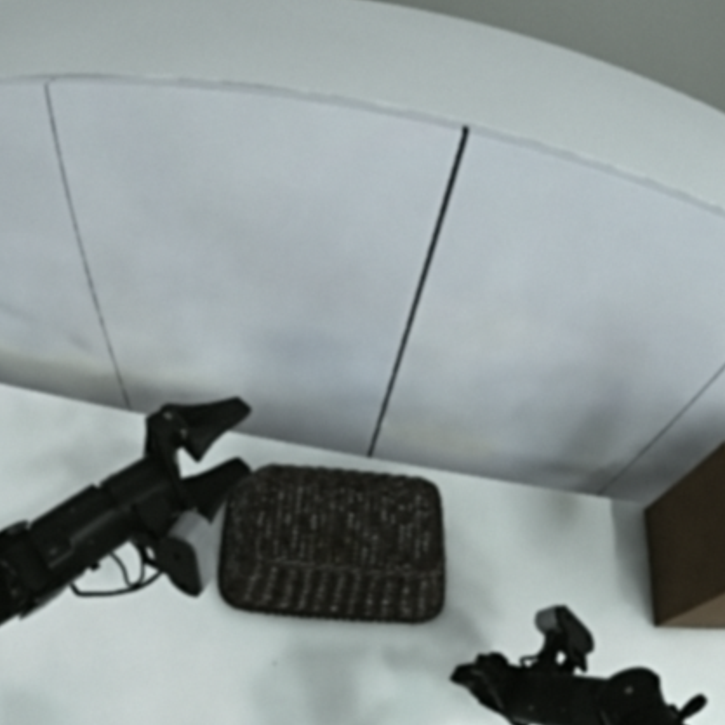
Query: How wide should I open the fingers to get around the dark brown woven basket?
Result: ~19.4 centimeters
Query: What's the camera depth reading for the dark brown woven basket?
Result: ~65.1 centimeters
